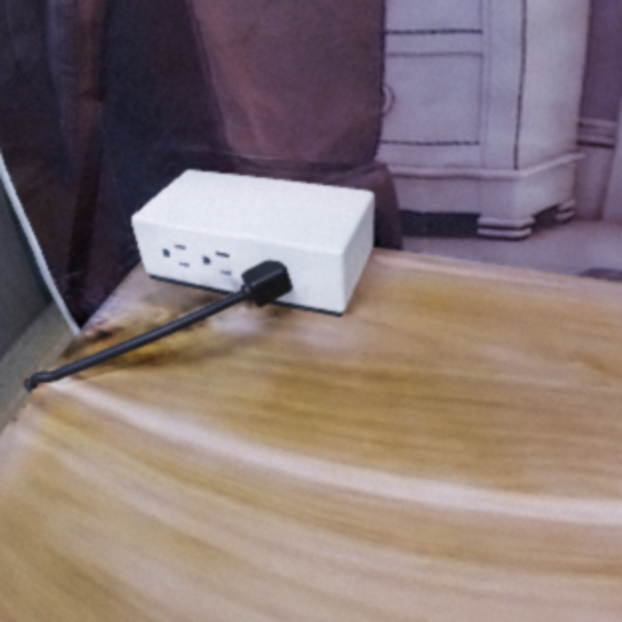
> Which of the surface at [525, 417] and the white power strip box located at [222, 218] is the camera farther from?
the white power strip box located at [222, 218]
> Estimate depth: the surface at [186, 581]. Report lengths in mm.
~181 mm
> Looking at this photo, what's the depth of the surface at [565, 481] in mm?
~194 mm
> Which lies at a shorter distance from the camera: the surface at [397, 347] or the surface at [335, 455]?
the surface at [335, 455]
> the depth at the surface at [617, 541] in mm?
~167 mm
> How far is the surface at [335, 455] located from the white power strip box located at [222, 218] in mm?
~149 mm
